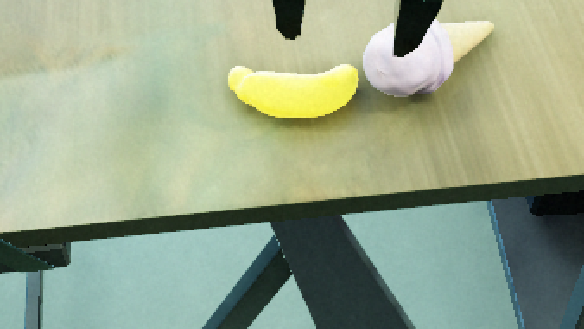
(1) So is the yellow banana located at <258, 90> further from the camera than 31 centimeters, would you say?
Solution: yes
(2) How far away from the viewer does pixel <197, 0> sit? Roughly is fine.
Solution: 59 centimeters
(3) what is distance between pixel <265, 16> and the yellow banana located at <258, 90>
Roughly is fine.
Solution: 8 centimeters
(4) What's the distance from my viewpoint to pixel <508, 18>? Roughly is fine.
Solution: 58 centimeters
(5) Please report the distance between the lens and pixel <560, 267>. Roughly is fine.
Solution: 116 centimeters
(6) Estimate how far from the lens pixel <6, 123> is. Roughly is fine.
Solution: 53 centimeters
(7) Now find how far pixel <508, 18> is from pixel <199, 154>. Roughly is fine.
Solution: 20 centimeters
